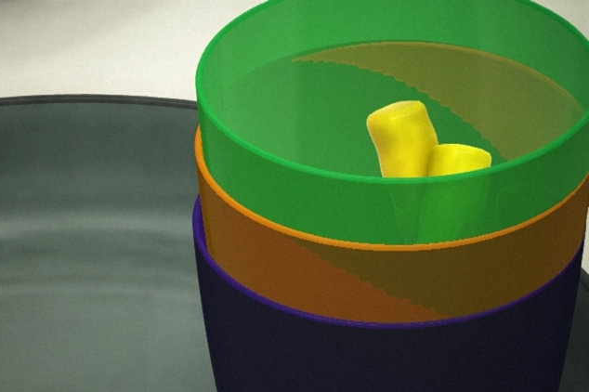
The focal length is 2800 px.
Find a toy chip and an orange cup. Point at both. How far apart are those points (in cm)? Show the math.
Toy chip: at (399, 137), depth ≈ 56.5 cm
Orange cup: at (514, 254), depth ≈ 51.9 cm
Offset in the image plane ≈ 3.0 cm
Depth offset = 56.5 − 51.9 = 4.6 cm
Distance = √(offset in the image plane² + depth offset²) = √(3.0² + 4.6²) = 5.5 cm
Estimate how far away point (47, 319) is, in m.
0.67
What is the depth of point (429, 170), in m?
0.57
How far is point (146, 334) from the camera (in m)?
0.66
